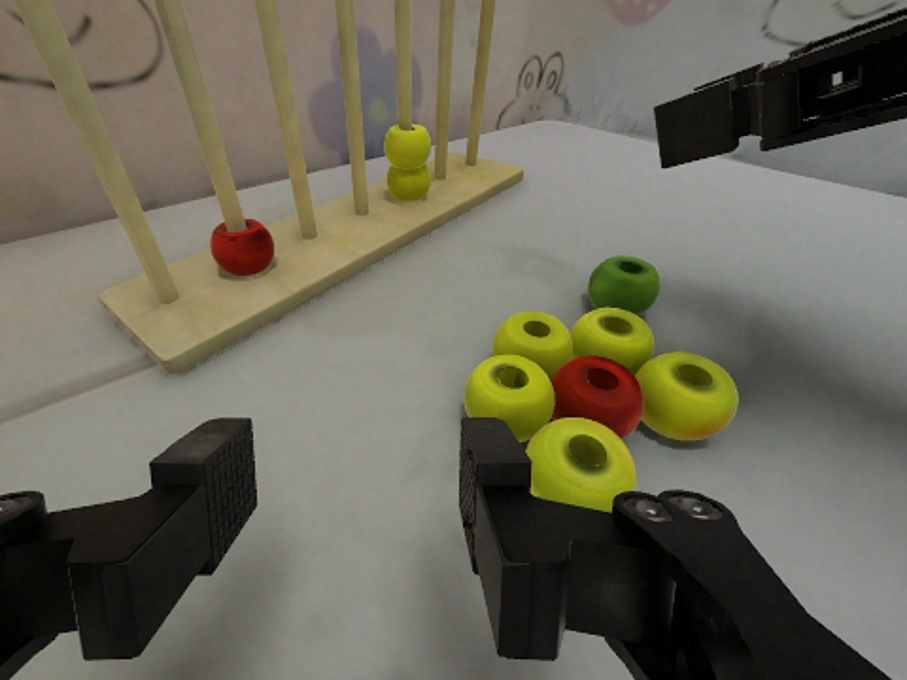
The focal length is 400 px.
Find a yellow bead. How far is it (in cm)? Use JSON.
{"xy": [409, 146], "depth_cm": 22.9}
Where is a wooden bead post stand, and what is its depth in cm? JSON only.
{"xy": [159, 314], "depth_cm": 16.7}
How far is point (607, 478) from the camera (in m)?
0.10
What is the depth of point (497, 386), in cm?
12.1
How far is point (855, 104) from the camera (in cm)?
9.2
